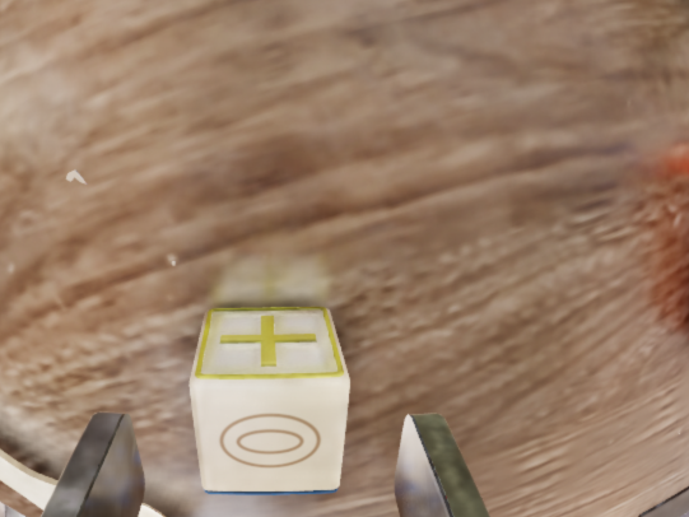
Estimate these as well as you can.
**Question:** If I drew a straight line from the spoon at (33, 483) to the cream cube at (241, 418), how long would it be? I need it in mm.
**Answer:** about 86 mm

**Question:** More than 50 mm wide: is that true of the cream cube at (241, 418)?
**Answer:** no

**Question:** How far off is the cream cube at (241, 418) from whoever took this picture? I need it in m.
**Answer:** about 0.083 m

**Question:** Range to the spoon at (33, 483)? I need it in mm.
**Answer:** about 117 mm

